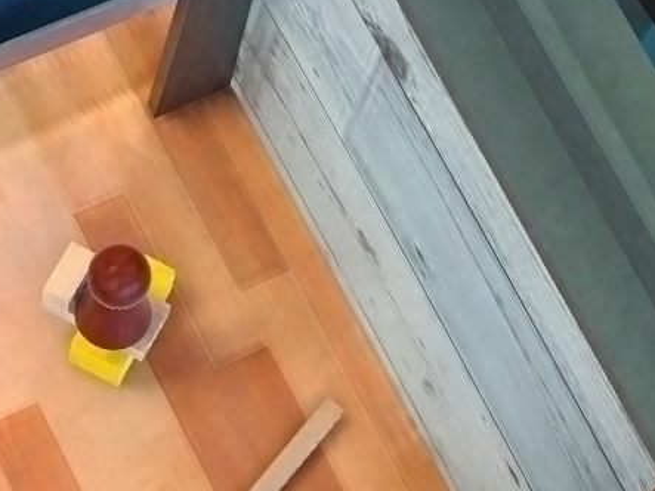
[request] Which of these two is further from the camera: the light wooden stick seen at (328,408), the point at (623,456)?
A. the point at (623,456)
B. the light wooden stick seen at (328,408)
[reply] B
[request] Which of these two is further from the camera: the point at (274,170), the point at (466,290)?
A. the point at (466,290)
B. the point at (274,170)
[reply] B
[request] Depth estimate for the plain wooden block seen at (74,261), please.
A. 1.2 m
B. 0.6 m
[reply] A
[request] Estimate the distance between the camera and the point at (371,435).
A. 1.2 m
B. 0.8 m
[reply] A
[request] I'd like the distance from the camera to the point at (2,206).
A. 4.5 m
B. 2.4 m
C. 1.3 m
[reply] C
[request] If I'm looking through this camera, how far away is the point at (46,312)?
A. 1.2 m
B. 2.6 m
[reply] A
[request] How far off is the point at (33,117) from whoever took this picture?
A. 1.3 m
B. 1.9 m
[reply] A
